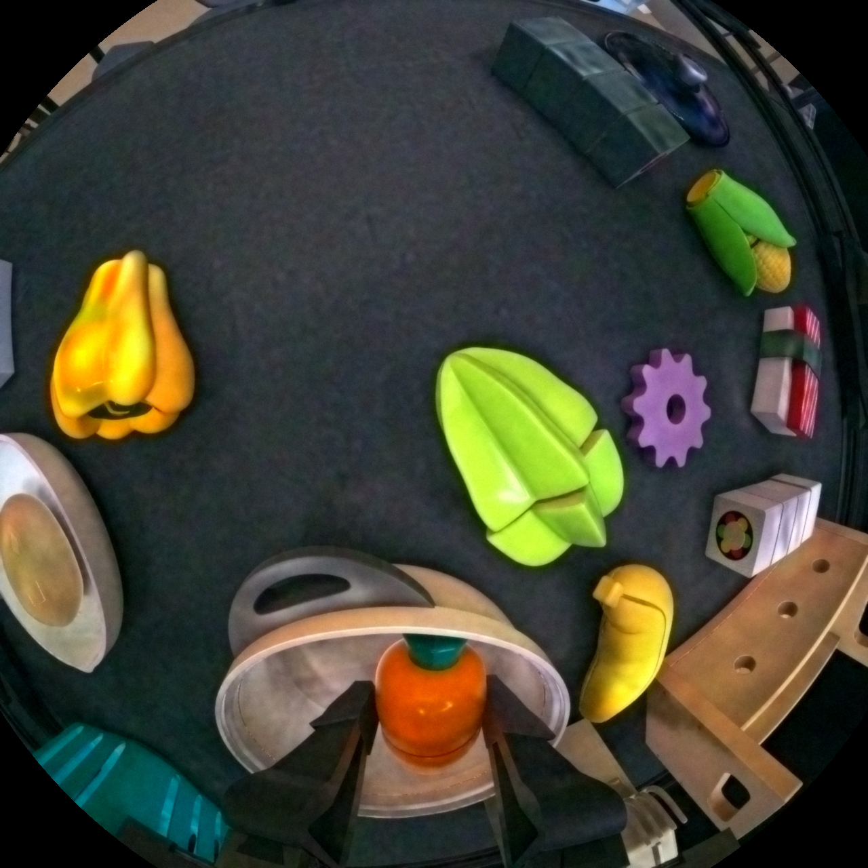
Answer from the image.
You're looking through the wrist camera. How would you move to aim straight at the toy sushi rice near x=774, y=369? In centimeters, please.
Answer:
20.0 cm to the right, 13.2 cm up.
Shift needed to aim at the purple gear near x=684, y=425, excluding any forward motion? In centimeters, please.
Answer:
11.5 cm to the right, 9.9 cm up.
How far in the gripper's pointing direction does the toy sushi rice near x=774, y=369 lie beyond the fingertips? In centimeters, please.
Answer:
3.6 cm.
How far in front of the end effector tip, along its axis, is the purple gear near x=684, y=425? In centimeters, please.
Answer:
2.8 cm.
